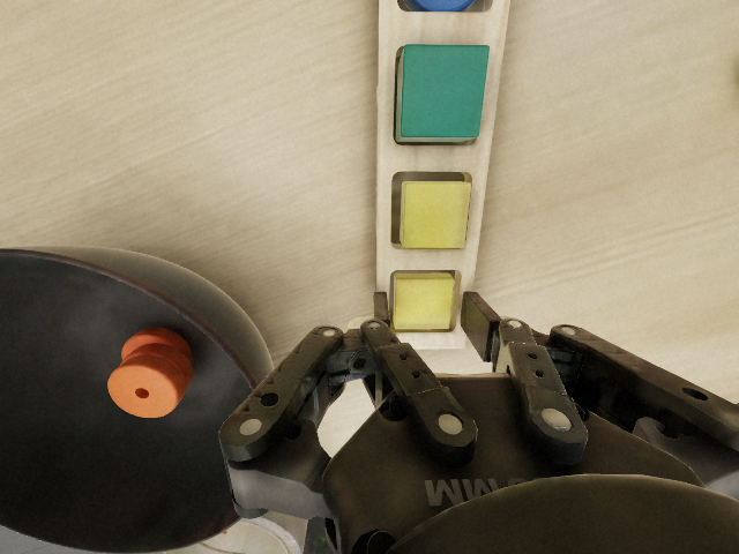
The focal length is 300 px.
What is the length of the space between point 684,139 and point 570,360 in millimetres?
140

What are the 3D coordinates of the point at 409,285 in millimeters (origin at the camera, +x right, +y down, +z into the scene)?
(22, 5, 165)

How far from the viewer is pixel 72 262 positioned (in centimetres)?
10.3

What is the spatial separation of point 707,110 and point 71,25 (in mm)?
308

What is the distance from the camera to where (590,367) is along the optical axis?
4.12 inches

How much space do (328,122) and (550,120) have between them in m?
0.112

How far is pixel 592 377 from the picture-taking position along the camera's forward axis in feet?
0.342

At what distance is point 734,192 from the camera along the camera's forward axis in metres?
0.163

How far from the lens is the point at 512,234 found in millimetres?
170

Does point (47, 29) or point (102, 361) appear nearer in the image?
point (47, 29)

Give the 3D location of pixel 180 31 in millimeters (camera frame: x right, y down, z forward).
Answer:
(-87, -113, 136)

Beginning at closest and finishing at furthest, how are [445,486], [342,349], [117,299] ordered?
[445,486]
[342,349]
[117,299]

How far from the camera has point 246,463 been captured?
0.073 metres

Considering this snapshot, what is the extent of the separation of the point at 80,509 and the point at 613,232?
1.129ft

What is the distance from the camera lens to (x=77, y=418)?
0.615 ft

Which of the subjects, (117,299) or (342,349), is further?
(117,299)

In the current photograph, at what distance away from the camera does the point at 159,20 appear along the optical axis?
13.4cm
